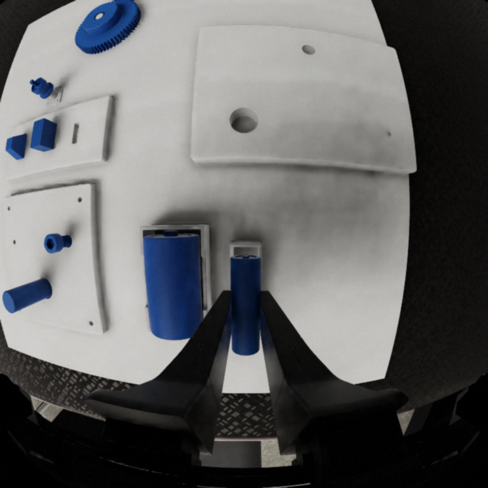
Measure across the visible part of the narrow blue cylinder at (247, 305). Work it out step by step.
True size ≈ 1.3 cm
Edges: (232, 305), (259, 305)
Size in the image = 259 - 232 = 27 px
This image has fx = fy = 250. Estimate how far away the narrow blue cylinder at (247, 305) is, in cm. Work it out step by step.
Distance from the camera = focal length × true size / size in the image = 250 × 1.3 / 27 = 12.0 cm
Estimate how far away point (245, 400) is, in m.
0.176
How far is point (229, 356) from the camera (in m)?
0.163
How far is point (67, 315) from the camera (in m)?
0.152
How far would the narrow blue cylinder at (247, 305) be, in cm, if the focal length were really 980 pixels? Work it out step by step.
Distance from the camera = focal length × true size / size in the image = 980 × 1.3 / 27 = 47.2 cm
